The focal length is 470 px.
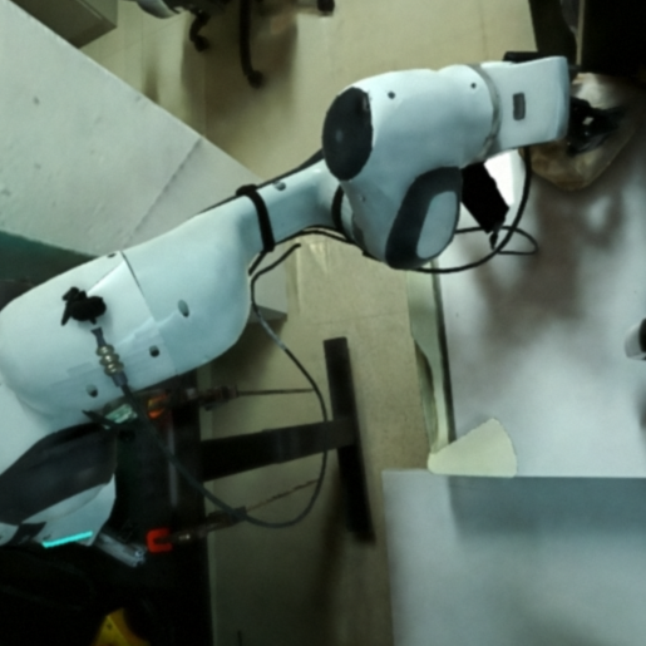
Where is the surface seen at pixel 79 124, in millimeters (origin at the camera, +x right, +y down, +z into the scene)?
(-526, -427, 1020)

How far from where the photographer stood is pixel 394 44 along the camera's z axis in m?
1.69

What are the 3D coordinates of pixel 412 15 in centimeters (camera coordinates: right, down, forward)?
(31.6, -108.5, 167.1)

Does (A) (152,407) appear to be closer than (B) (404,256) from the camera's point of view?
No

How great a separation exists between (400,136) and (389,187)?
0.142ft

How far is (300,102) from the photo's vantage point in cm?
183.9

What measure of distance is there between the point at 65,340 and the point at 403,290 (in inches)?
51.79

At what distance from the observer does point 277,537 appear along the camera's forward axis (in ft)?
5.37

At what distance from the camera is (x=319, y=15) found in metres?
1.85

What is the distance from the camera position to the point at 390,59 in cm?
168.6

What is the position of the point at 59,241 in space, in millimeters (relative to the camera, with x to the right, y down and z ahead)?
(-527, -162, 941)

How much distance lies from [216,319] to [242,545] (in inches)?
62.25

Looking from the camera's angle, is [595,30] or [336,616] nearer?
[595,30]

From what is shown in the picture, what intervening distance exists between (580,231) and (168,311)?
1.667 ft

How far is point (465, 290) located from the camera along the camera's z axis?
636 mm

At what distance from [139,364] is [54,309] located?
0.221 ft

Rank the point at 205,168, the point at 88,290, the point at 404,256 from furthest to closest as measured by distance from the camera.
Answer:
the point at 205,168 → the point at 404,256 → the point at 88,290

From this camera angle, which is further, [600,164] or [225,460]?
[225,460]

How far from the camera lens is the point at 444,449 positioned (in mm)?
612

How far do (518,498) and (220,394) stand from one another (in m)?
0.50

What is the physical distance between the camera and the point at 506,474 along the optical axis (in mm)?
576

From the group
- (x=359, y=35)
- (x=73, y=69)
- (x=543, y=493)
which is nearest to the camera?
(x=543, y=493)

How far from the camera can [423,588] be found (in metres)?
0.74
